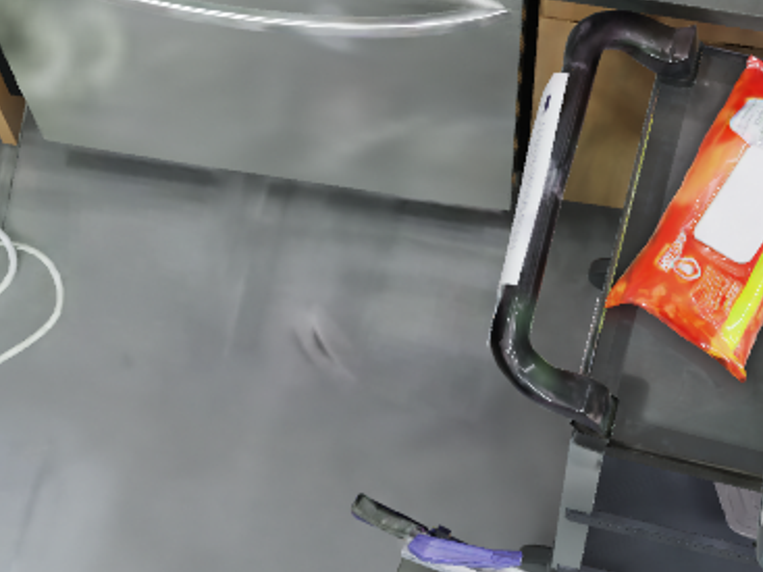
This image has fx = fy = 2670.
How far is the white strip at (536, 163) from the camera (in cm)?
263.3
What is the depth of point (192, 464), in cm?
338.3
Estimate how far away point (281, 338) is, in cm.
342.7
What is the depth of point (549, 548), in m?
3.269
